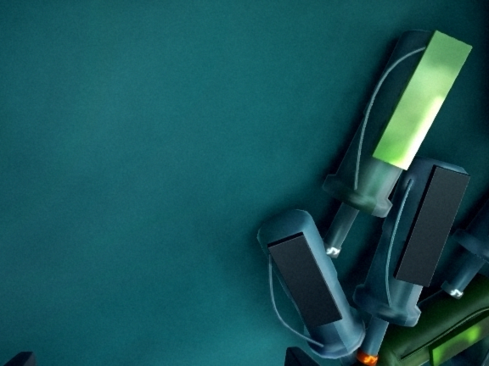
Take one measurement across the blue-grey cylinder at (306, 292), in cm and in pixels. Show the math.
Physical span ≈ 3.2 cm
Edge pixels: (273, 309), (336, 277)
Span in the image = sqrt((336 - 273)^2 + (309 - 277)^2) = 71 px
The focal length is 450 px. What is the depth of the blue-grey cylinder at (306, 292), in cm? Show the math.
Distance = focal length * physical span / span in the image = 450 * 3.2 / 71 = 20.3 cm
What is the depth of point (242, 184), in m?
0.20
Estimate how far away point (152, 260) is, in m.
0.21
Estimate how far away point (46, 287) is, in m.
0.20
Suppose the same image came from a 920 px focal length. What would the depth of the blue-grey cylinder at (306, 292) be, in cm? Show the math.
Distance = focal length * physical span / span in the image = 920 * 3.2 / 71 = 41.5 cm
